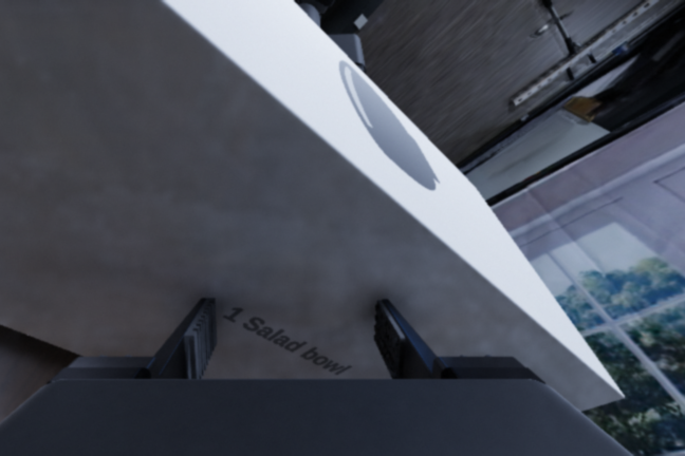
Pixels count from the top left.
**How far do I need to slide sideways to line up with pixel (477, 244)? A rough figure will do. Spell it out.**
Right: ten centimetres

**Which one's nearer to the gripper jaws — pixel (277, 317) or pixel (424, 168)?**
Pixel (277, 317)

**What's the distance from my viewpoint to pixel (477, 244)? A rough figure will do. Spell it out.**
Twenty centimetres

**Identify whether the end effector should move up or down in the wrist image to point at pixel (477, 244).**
Up

